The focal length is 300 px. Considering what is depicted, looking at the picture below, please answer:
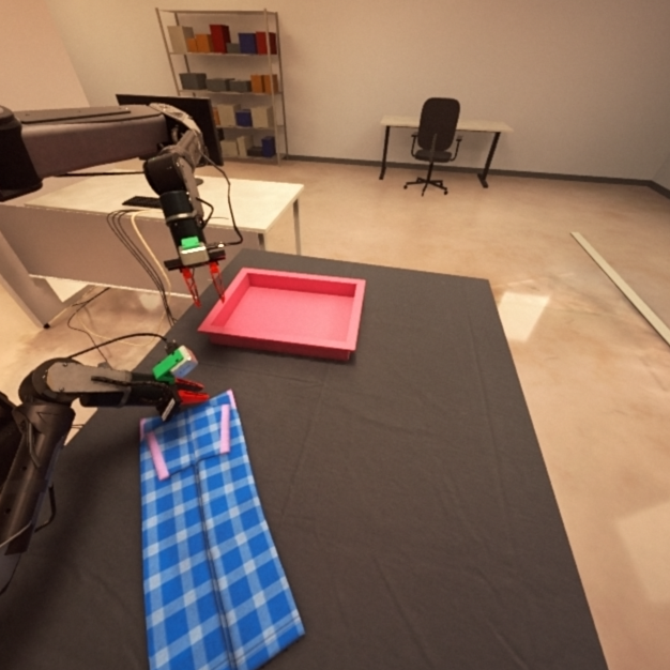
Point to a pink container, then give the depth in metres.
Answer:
[303,306], 0.893 metres

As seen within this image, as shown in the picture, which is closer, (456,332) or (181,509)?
(181,509)

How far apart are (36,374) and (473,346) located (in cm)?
84.6

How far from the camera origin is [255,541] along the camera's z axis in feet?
1.507

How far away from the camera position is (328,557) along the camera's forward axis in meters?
0.454

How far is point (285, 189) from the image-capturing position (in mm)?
2046

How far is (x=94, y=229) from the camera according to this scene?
5.325 feet

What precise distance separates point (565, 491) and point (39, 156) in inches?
82.03

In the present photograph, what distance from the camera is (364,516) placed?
495 mm

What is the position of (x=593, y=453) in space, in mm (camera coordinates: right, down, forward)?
(1325, 606, 1565)

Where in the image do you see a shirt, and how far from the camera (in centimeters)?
[202,528], 47.0 centimeters

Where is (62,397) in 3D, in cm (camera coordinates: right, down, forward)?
(-36.7, 8.4, 40.9)

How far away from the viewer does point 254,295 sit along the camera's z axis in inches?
36.49

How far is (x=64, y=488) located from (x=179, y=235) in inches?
18.76

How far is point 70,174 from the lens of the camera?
0.594 m

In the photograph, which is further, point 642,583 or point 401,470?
point 642,583

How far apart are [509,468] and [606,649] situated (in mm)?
1141

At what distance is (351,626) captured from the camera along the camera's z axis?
1.311 ft

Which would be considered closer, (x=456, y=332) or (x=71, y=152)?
(x=71, y=152)
